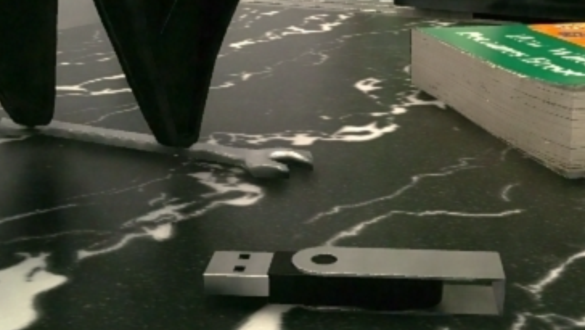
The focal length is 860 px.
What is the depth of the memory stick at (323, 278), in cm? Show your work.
Physical span ≈ 5.8 cm
Opposite edges: (204, 275), (506, 285)
Apparent span = sqrt((506 - 204)^2 + (285 - 275)^2) = 302 px
Distance = focal length * physical span / apparent span = 860 * 5.8 / 302 = 16.5 cm
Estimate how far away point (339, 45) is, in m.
0.45
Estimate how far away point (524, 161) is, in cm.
26.1
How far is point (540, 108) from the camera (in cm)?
25.6
